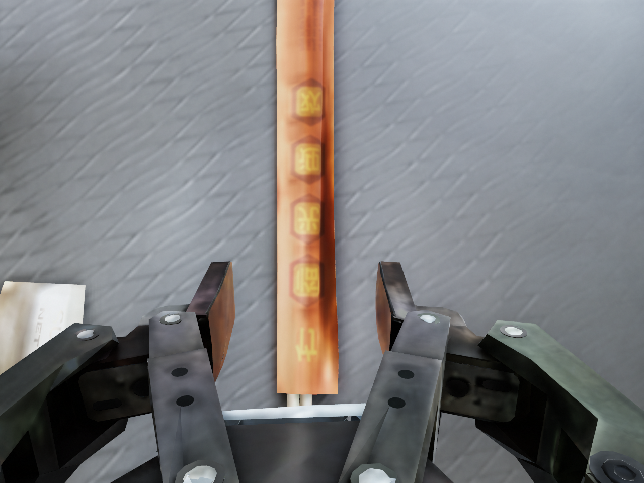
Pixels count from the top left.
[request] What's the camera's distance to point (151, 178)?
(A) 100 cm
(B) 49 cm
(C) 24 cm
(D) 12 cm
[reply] (C) 24 cm
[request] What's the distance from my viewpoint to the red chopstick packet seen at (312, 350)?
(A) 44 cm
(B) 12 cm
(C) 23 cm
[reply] (C) 23 cm
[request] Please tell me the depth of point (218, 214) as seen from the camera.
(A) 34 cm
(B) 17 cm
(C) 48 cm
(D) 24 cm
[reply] (D) 24 cm
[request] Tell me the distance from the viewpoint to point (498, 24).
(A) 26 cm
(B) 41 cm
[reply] (A) 26 cm
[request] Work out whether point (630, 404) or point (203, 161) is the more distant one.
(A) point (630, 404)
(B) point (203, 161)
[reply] (B) point (203, 161)
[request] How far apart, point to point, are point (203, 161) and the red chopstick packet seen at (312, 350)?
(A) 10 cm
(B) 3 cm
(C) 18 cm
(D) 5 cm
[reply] (A) 10 cm
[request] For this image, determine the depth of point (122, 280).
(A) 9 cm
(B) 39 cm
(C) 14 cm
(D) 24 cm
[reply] (D) 24 cm
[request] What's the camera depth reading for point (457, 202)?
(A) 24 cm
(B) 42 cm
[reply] (A) 24 cm
